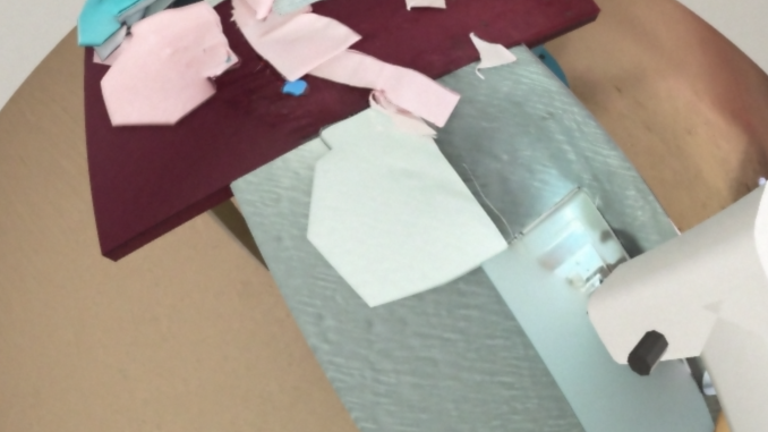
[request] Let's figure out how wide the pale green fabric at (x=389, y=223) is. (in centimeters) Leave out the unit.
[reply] 17.0
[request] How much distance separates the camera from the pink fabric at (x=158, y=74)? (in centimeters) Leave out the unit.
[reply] 46.3
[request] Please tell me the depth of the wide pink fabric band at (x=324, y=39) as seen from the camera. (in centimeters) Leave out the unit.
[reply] 49.6
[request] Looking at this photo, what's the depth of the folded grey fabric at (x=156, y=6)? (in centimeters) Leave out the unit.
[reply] 54.4
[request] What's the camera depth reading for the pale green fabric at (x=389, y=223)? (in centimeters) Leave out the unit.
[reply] 36.4
